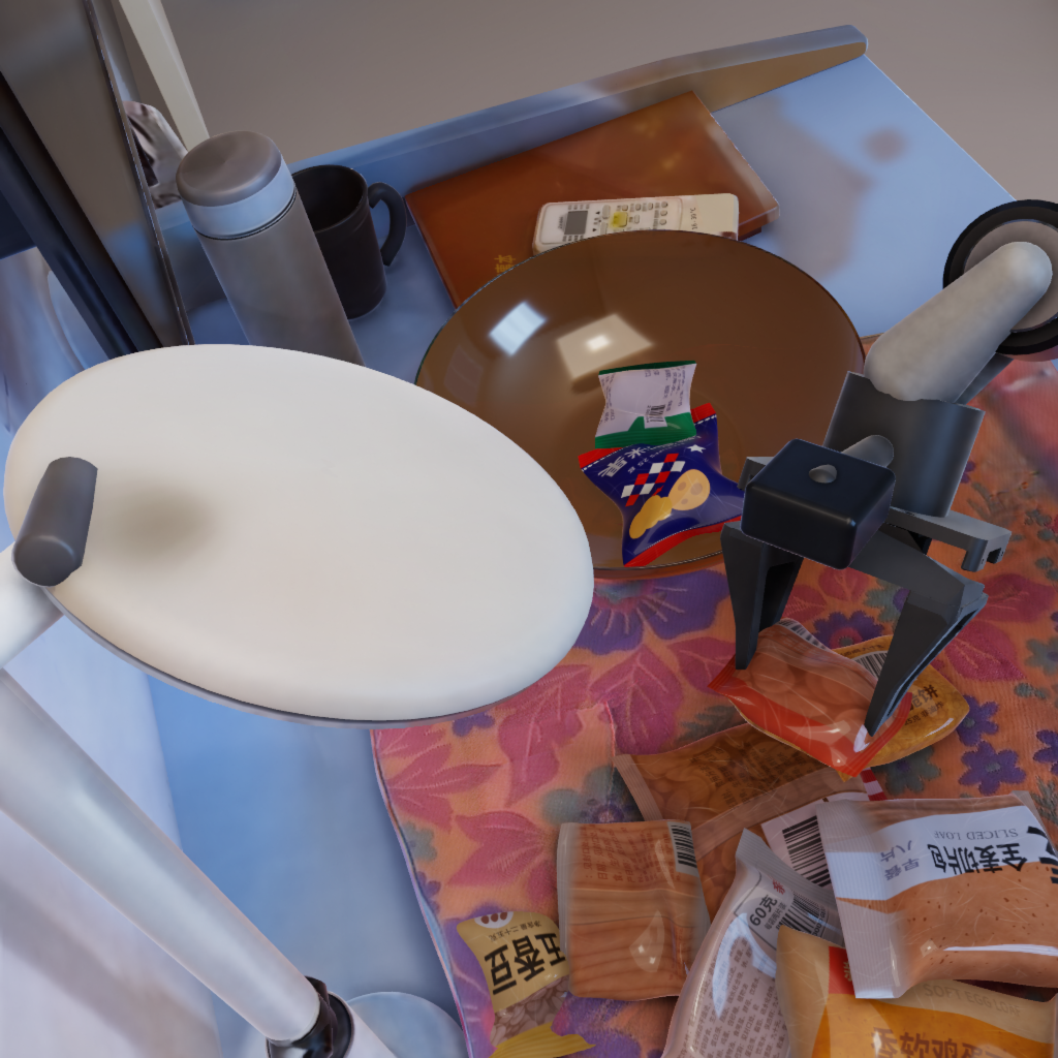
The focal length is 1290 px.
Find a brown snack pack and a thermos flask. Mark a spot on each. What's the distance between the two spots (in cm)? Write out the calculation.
Brown snack pack: at (627, 890), depth ≈ 65.8 cm
Thermos flask: at (266, 279), depth ≈ 83.6 cm
Offset in the image plane ≈ 41.1 cm
Depth offset = 83.6 − 65.8 = 17.8 cm
Straight-line distance = √(offset in the image plane² + depth offset²) = √(41.1² + 17.8²) = 44.8 cm
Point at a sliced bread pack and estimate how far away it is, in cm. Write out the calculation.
Position in the image: (951, 863)
Opposite edges: (934, 798), (946, 979)
Span in the image = √((946 − 934)² + (979 − 798)²) = 181 px
Physical span ≈ 8.6 cm
Distance from the camera = focal length × physical span / span in the image = 1290 × 8.6 / 181 = 61.3 cm
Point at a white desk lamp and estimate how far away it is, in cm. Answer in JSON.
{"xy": [464, 597], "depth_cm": 33.5}
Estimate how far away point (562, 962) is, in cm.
64.5
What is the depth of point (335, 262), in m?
0.95
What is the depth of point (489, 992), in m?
0.64
